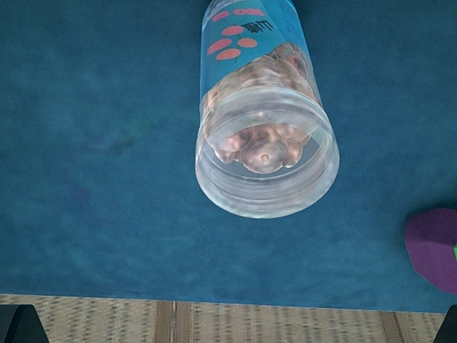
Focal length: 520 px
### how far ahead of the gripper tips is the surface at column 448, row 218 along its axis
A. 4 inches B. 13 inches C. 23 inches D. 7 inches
D. 7 inches

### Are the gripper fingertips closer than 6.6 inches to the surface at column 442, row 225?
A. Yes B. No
B. No

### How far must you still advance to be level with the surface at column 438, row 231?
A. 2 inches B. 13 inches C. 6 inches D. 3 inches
C. 6 inches

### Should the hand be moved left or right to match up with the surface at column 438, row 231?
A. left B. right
B. right

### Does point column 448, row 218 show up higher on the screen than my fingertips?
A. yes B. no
A. yes

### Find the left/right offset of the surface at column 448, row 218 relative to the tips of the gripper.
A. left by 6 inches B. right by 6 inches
B. right by 6 inches

